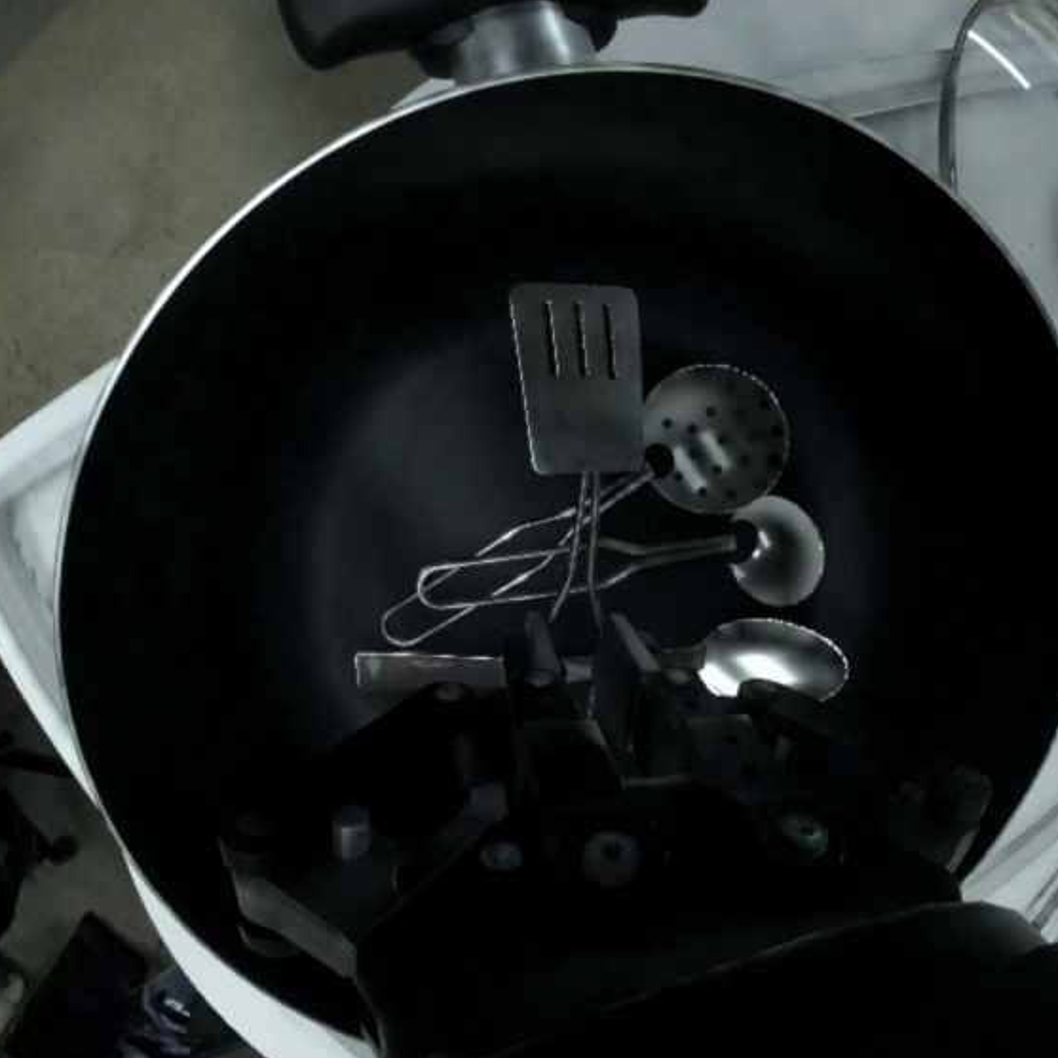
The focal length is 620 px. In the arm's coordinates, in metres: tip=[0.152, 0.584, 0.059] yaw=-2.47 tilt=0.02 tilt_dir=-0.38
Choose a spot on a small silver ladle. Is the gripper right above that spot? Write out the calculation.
Small silver ladle: pixel (787, 582)
Spot straight below the gripper: (553, 601)
Error right in the image ≈ 0.080 m
Error up in the image ≈ 0.011 m
Image right, in the arm's axes = (cos(yaw), sin(yaw)) = (cos(-2.47), sin(-2.47)) = (-0.783, -0.622)
Image up, in the arm's axes = (-sin(yaw), cos(yaw)) = (0.622, -0.783)
Move = error right × image right + error up × image up = 0.080 × (-0.783, -0.622) + 0.011 × (0.622, -0.783) = (-0.056, -0.058) m
New position = tip + move = (0.152, 0.584) + (-0.056, -0.058) = (0.096, 0.526) m
Distance to move = √((-0.056)² + (-0.058)²) = 0.081 m
Lined up (within 0.02 m)? 0.081 ≥ 0.02, so no
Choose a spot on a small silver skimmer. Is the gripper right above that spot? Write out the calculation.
Small silver skimmer: pixel (717, 451)
Spot straight below the gripper: (553, 601)
Error right in the image ≈ 0.051 m
Error up in the image ≈ 0.053 m
Image right, in the arm's axes = (cos(yaw), sin(yaw)) = (cos(-2.47), sin(-2.47)) = (-0.783, -0.622)
Image up, in the arm's axes = (-sin(yaw), cos(yaw)) = (0.622, -0.783)
Move = error right × image right + error up × image up = 0.051 × (-0.783, -0.622) + 0.053 × (0.622, -0.783) = (-0.007, -0.073) m
New position = tip + move = (0.152, 0.584) + (-0.007, -0.073) = (0.145, 0.511) m
Distance to move = √((-0.007)² + (-0.073)²) = 0.073 m
Lined up (within 0.02 m)? 0.073 ≥ 0.02, so no
